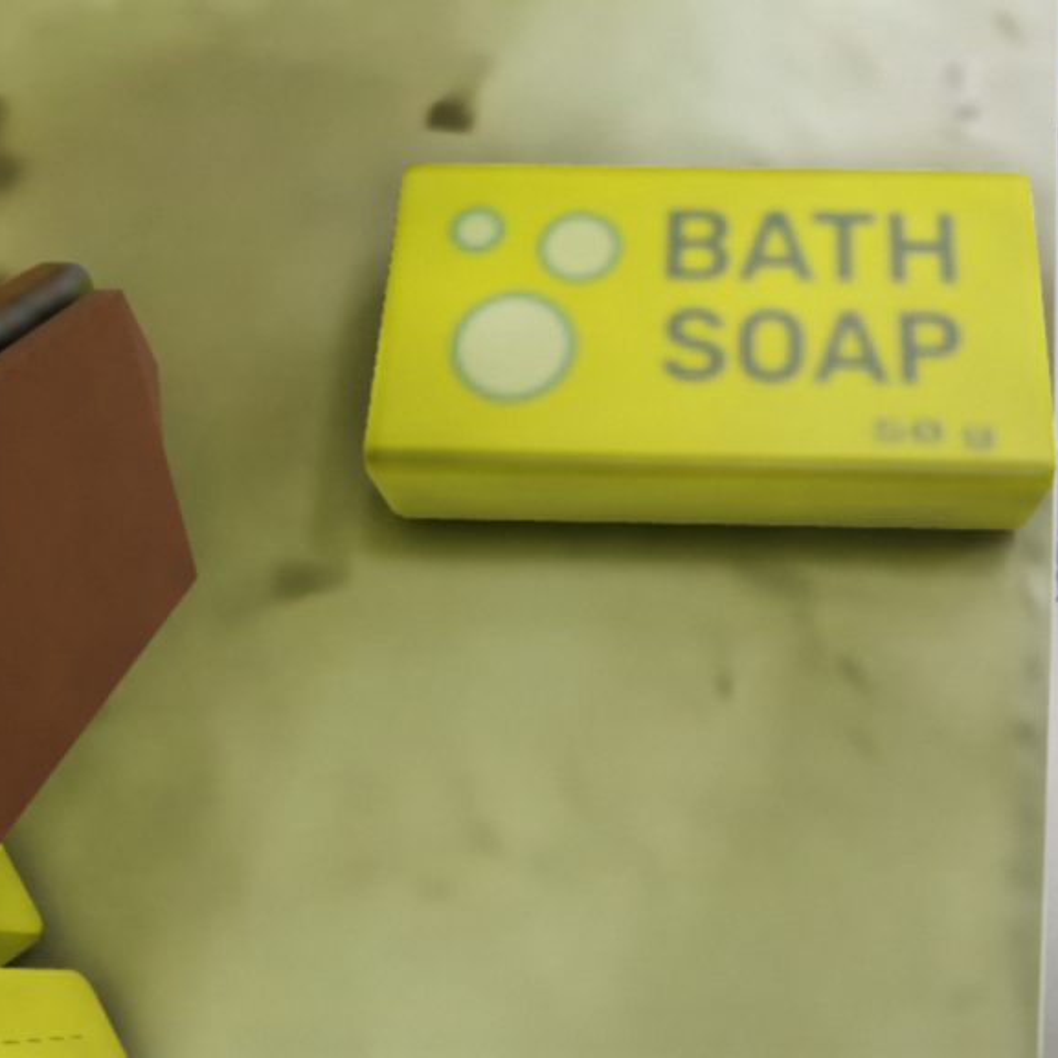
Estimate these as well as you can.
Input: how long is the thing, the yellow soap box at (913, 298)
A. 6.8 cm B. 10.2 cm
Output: A.
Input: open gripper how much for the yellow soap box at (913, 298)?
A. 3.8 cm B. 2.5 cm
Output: A.
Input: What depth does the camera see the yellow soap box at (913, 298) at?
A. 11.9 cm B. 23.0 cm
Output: A.
